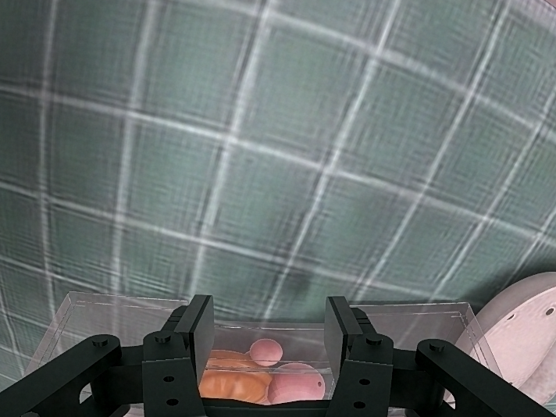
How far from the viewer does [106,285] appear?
177mm

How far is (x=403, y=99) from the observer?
0.13 m

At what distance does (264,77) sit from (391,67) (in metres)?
0.04

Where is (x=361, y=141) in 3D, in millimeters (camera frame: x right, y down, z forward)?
(31, -25, 140)

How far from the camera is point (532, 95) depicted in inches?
5.03

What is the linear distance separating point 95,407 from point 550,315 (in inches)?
9.43

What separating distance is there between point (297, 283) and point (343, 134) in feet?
0.24

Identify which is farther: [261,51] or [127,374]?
[261,51]

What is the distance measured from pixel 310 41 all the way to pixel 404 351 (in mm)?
104

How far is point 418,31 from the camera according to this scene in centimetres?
11.8

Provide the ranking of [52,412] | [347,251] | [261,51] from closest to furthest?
[52,412], [261,51], [347,251]

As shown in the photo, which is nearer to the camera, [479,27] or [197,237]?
[479,27]

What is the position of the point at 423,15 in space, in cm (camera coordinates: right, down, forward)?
(5.0, -6.6, 11.5)

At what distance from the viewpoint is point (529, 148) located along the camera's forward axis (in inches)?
5.49

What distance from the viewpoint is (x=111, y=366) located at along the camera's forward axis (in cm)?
9.7

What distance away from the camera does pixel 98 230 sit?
6.31 inches

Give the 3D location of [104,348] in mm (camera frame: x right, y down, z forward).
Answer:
(-49, 40, 97)

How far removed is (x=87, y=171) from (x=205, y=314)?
0.08 m

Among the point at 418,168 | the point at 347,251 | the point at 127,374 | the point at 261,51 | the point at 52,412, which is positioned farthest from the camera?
the point at 347,251

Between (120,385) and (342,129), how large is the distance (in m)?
0.11

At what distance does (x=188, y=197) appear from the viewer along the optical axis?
0.15 metres

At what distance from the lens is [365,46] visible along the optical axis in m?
0.12

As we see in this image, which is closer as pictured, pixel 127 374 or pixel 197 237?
pixel 127 374
